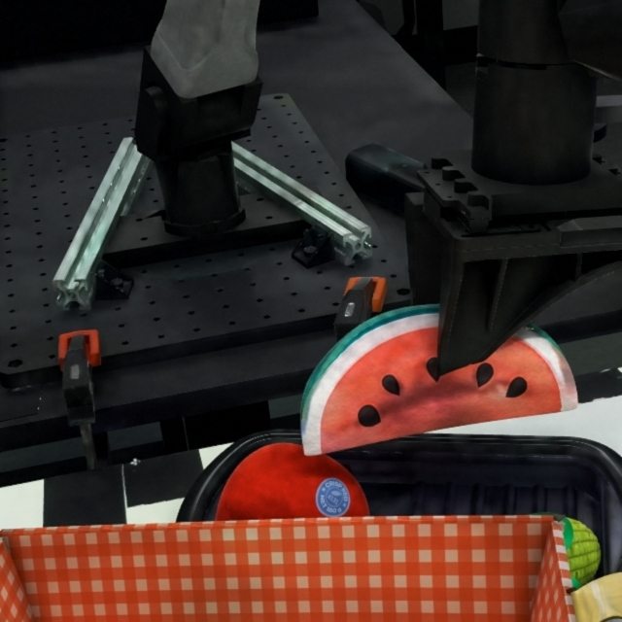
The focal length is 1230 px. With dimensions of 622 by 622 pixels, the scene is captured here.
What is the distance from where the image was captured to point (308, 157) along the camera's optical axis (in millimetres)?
1122

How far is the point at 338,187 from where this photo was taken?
3.484 ft

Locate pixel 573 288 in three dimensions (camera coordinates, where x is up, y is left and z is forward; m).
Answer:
(0.011, -0.124, 0.580)

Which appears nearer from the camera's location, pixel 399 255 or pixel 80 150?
pixel 399 255

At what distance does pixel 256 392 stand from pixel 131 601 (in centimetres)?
27.5

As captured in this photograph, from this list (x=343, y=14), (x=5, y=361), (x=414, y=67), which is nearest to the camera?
(x=5, y=361)

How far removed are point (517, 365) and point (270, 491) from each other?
0.14 meters

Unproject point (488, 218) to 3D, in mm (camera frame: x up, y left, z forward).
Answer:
(42, -80, 557)

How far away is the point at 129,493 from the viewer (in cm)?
76.6

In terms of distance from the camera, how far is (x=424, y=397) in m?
0.61

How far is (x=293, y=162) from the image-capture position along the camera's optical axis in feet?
3.66

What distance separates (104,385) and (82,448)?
1.46 metres

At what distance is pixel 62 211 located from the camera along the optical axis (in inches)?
41.77

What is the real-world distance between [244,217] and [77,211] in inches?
6.59

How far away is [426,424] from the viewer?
0.61 meters

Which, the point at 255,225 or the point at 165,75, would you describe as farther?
the point at 255,225

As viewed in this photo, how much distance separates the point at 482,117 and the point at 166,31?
1.185 ft

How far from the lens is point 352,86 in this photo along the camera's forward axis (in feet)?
4.30

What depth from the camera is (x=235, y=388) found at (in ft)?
2.74

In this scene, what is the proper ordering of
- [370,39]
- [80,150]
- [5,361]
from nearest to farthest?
1. [5,361]
2. [80,150]
3. [370,39]

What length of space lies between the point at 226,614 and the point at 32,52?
104.7 centimetres

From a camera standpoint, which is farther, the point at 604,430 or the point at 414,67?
the point at 414,67

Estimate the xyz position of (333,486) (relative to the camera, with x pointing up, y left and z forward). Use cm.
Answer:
(-9.1, -1.2, 64.1)
